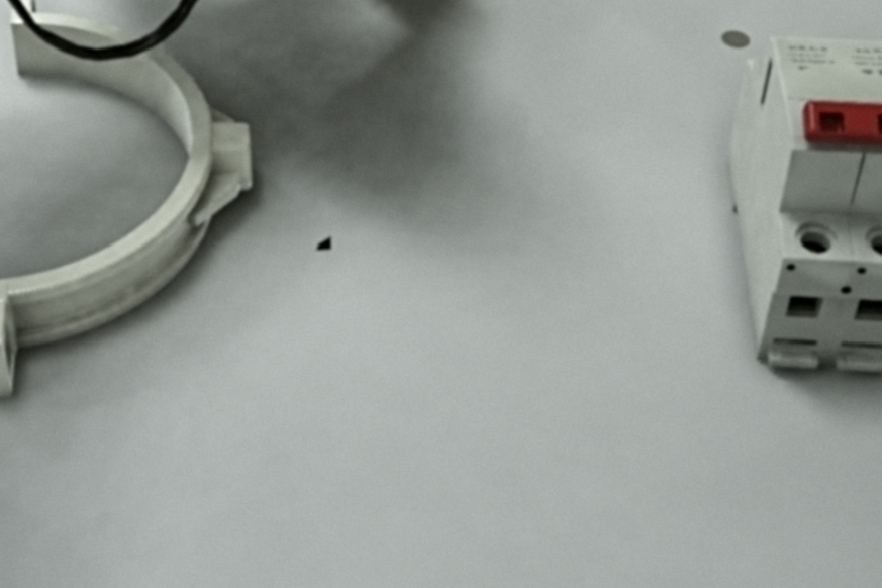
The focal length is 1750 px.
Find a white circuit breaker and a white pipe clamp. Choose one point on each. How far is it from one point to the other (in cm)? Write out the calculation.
White circuit breaker: pixel (828, 259), depth: about 41.7 cm
White pipe clamp: pixel (92, 303), depth: about 44.9 cm
Offset across the image: about 18.0 cm
Depth offset = 44.9 - 41.7 = 3.2 cm
Straight-line distance = sqrt(offset across the image^2 + depth offset^2) = sqrt(18.0^2 + 3.2^2) = 18.3 cm
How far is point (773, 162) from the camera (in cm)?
43.4
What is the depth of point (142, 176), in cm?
49.6
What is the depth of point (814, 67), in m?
0.434
